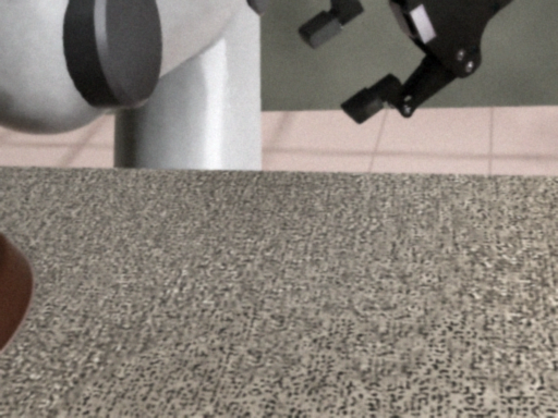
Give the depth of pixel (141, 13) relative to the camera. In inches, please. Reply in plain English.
Pixel (141, 13) sits about 19.8 in away.
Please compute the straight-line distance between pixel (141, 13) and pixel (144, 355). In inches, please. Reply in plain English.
My estimate is 11.1 in.
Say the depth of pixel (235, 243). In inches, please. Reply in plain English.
Roughly 14.5 in from the viewpoint.
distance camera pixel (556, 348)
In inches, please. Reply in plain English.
I'd estimate 11.2 in.
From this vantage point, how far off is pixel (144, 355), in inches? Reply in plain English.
Looks like 12.2 in.
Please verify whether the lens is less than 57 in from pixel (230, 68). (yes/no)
yes
